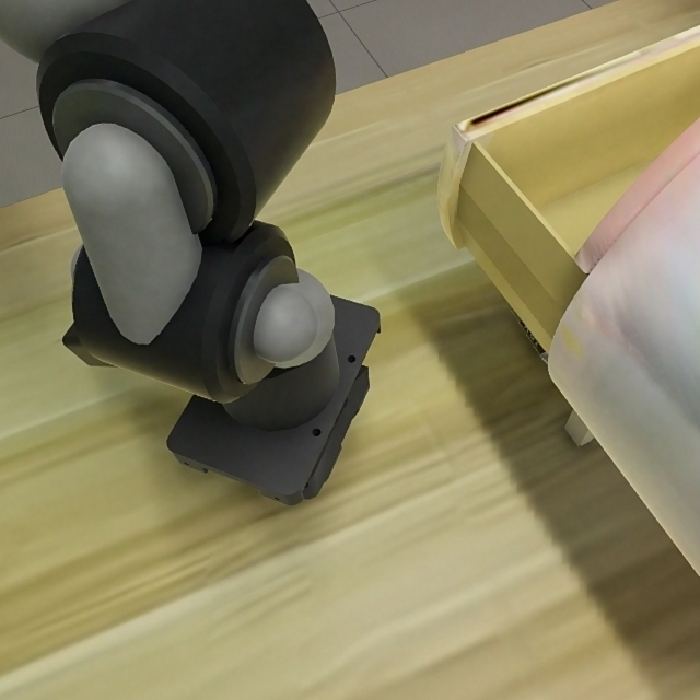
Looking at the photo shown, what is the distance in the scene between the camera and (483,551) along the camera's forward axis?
37.5 centimetres

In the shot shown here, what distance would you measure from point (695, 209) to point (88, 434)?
1.165 feet

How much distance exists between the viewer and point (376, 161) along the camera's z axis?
537 millimetres

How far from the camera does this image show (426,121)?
557mm

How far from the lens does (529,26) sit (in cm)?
181.0

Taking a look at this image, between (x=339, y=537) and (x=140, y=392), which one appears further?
(x=140, y=392)

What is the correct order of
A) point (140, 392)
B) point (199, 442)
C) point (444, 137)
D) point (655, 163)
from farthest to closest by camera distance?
point (444, 137) > point (140, 392) > point (199, 442) > point (655, 163)

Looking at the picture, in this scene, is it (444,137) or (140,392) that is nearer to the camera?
(140,392)

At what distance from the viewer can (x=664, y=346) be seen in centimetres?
23.6

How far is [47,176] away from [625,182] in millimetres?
1546

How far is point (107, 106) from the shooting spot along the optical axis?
16.1cm

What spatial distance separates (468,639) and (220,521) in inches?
5.87

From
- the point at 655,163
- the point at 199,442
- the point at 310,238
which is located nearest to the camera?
the point at 655,163

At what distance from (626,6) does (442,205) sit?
420mm

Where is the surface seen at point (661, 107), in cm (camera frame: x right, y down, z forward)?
(15.9, -12.4, 35.1)

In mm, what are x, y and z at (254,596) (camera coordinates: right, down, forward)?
(-51, 132, 370)

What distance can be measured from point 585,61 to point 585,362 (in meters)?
0.412

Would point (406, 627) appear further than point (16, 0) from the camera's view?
Yes

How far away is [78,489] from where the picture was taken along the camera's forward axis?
408 mm

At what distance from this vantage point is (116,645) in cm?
36.1

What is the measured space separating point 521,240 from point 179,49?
7.07 inches

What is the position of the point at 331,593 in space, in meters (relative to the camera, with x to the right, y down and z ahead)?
(-0.010, 0.130, 0.368)

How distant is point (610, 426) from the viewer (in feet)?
0.910
